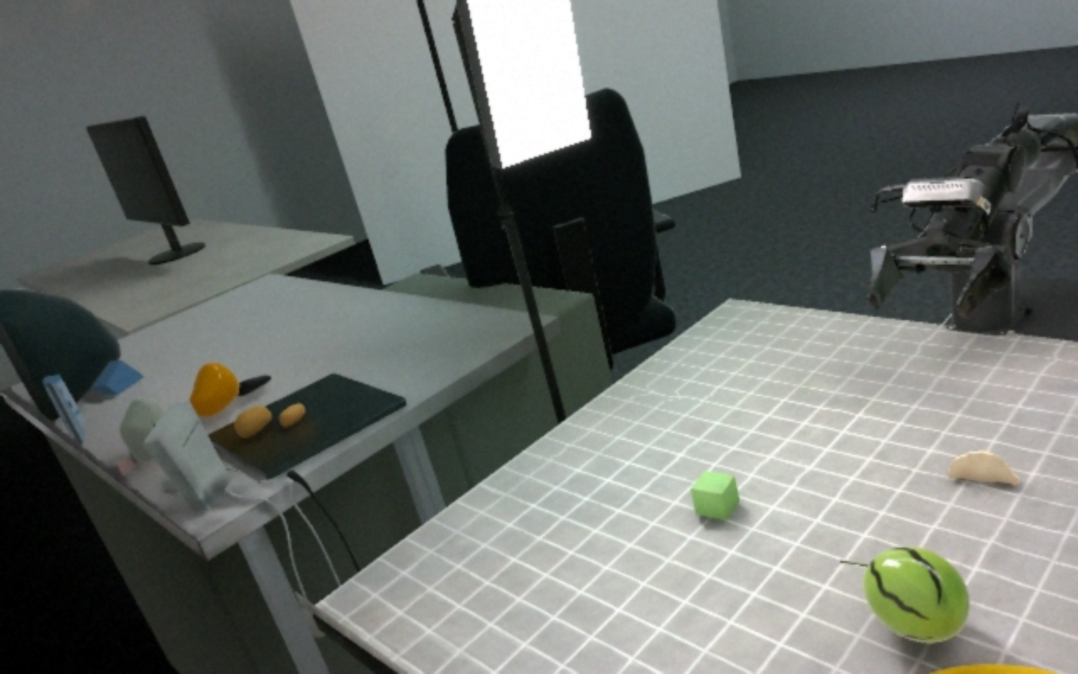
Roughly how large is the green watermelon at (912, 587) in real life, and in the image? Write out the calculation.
Real span: about 6.8 cm
Endpoints: (873, 613), (950, 564)
Span in the image = sqrt((950 - 873)^2 + (613 - 564)^2) = 91 px
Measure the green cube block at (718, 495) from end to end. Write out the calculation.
Real span: about 5.3 cm
Endpoints: (690, 491), (739, 499)
Span in the image = sqrt((739 - 690)^2 + (499 - 491)^2) = 50 px
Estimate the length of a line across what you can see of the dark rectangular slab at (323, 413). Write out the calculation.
Real span: about 24.6 cm
Endpoints: (236, 458), (377, 387)
Span in the image = sqrt((377 - 236)^2 + (458 - 387)^2) = 158 px
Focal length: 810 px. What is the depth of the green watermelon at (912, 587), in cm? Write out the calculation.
Distance = focal length * real span / span in the image = 810 * 6.8 / 91 = 60.5 cm
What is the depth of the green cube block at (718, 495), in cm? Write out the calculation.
Distance = focal length * real span / span in the image = 810 * 5.3 / 50 = 85.9 cm
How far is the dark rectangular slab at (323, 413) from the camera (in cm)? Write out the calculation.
Distance = focal length * real span / span in the image = 810 * 24.6 / 158 = 126.1 cm
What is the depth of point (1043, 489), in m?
0.753
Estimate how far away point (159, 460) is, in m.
1.091
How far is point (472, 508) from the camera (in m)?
0.946
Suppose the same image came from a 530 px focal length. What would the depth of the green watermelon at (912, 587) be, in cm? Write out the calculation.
Distance = focal length * real span / span in the image = 530 * 6.8 / 91 = 39.6 cm
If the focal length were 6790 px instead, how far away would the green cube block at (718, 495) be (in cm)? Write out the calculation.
Distance = focal length * real span / span in the image = 6790 * 5.3 / 50 = 719.7 cm
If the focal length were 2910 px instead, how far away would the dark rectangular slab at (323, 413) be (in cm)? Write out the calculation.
Distance = focal length * real span / span in the image = 2910 * 24.6 / 158 = 453.1 cm
